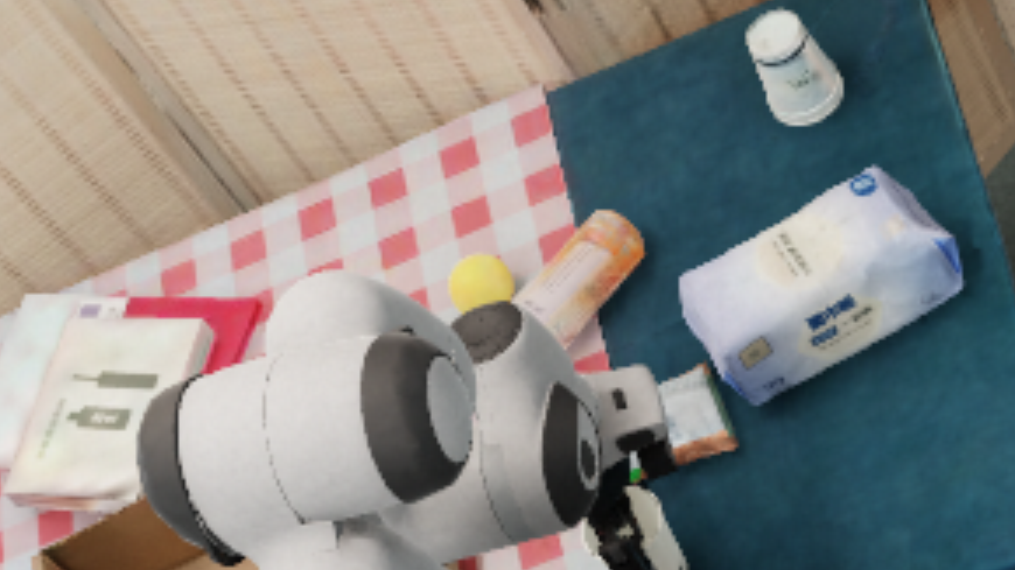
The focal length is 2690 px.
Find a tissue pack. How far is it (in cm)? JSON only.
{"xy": [897, 250], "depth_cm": 232.9}
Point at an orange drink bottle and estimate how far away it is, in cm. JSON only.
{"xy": [610, 260], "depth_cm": 252.4}
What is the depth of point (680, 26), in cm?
288.2
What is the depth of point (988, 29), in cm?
323.0
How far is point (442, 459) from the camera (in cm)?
164.8
